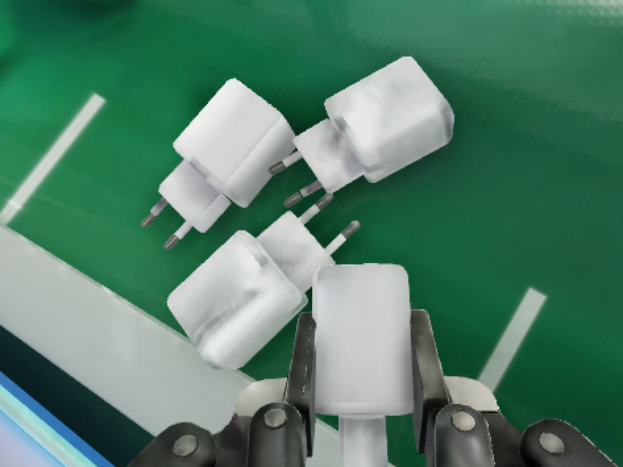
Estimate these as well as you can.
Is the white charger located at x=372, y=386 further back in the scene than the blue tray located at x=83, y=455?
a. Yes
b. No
b. No
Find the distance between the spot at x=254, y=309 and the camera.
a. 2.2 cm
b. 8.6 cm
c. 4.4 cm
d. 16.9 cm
d. 16.9 cm
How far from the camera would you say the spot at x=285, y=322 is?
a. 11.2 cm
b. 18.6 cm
b. 18.6 cm
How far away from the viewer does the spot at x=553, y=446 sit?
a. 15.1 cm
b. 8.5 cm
b. 8.5 cm
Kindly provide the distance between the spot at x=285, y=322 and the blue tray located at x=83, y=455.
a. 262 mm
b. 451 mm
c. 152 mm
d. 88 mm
d. 88 mm
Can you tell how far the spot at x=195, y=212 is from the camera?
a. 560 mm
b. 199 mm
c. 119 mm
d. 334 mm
b. 199 mm
